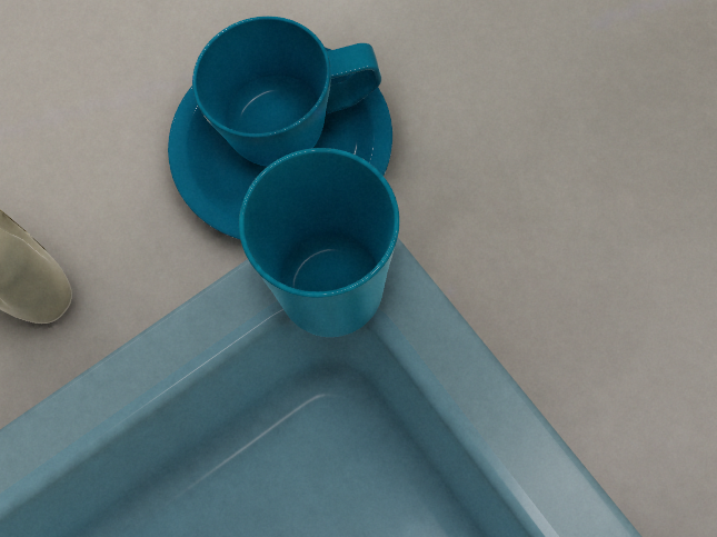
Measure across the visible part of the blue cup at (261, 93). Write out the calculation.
Physical span ≈ 5.6 cm
Edge pixels: (219, 133), (319, 40)
Span in pixels = √((319 - 219)² + (133 - 40)²) = 137 px
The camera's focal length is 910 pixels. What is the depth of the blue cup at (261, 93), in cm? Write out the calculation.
Distance from the camera = focal length · physical span / span in pixels = 910 · 5.6 / 137 = 37.2 cm
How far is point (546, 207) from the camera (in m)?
0.377
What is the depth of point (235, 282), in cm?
28.9
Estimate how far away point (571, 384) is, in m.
0.347
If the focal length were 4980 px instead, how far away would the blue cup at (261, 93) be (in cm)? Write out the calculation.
Distance from the camera = focal length · physical span / span in pixels = 4980 · 5.6 / 137 = 203.6 cm
